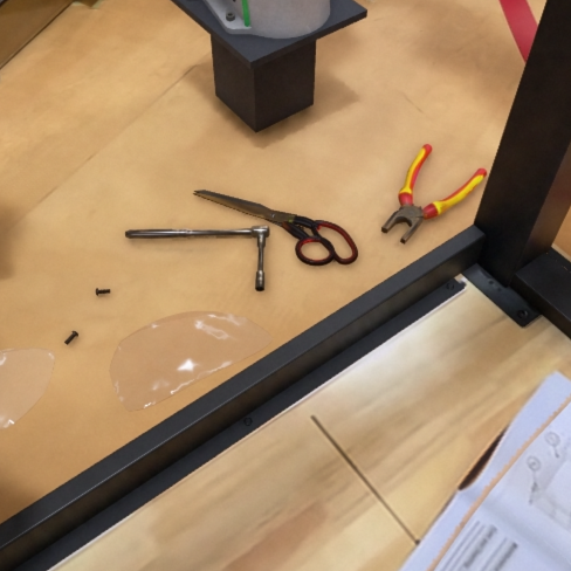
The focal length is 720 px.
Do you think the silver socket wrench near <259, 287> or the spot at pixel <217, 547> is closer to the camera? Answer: the spot at pixel <217, 547>
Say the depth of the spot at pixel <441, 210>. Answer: Approximately 1037 millimeters.
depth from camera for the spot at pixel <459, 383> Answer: Close to 847 millimeters.
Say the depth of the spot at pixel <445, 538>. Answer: Its depth is about 741 millimeters.
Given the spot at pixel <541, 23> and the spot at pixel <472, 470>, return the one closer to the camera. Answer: The spot at pixel <541, 23>.
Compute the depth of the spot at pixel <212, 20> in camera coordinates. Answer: That's 1007 millimeters.
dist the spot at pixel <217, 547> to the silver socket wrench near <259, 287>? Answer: 355 millimeters or so.
